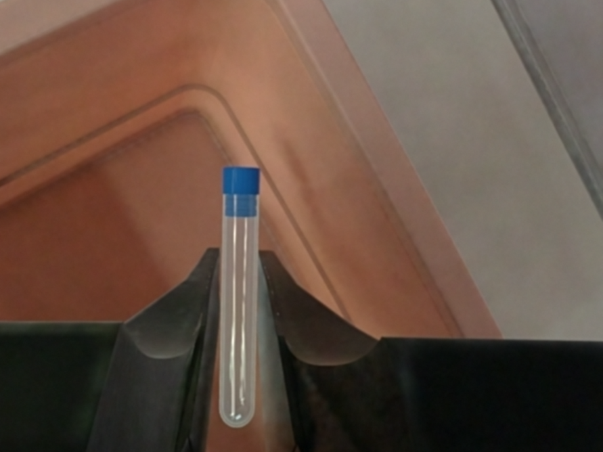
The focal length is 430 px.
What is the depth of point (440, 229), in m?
0.120
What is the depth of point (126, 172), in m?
0.242
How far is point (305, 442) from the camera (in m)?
0.062
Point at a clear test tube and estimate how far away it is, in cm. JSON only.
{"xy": [242, 390], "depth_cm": 13.7}
